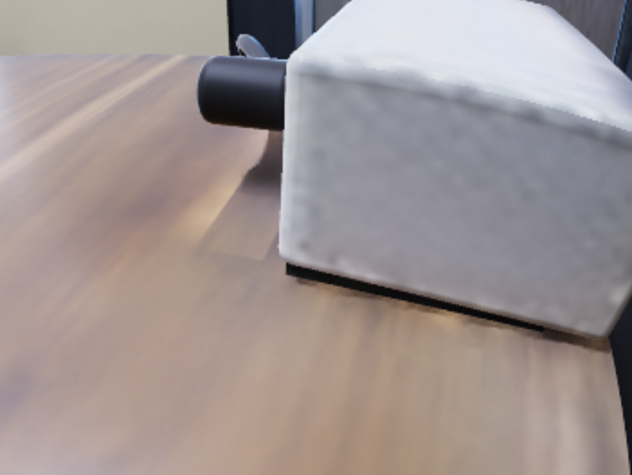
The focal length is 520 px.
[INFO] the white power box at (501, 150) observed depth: 8.0 cm
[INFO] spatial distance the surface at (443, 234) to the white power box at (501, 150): 1.9 cm
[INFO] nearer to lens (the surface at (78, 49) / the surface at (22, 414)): the surface at (22, 414)
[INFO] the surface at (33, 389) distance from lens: 7.8 cm
